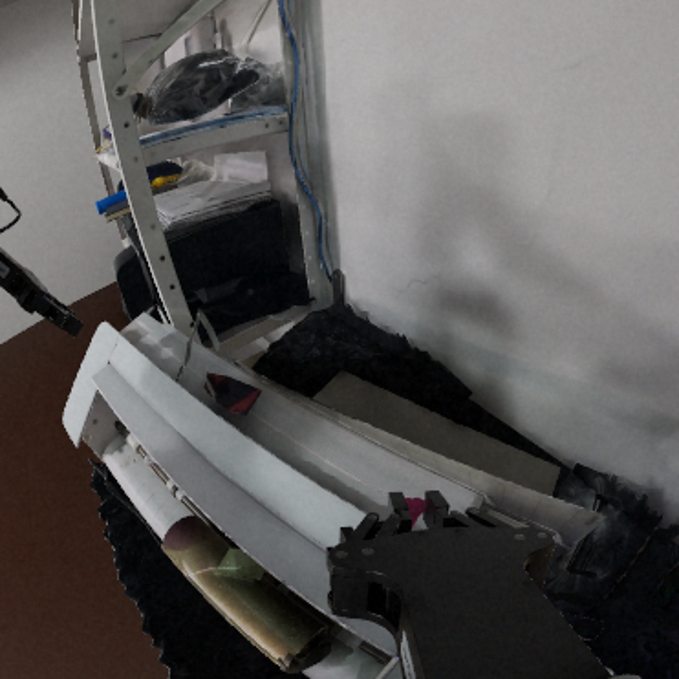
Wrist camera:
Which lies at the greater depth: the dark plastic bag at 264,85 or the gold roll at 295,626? the dark plastic bag
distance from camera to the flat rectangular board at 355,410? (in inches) 19.3 inches
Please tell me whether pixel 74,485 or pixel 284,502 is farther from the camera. pixel 74,485
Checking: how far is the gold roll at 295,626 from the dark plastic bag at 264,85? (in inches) 27.2 inches
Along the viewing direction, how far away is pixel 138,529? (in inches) 13.6 inches
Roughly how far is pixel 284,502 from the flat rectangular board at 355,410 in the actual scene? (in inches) 10.6 inches
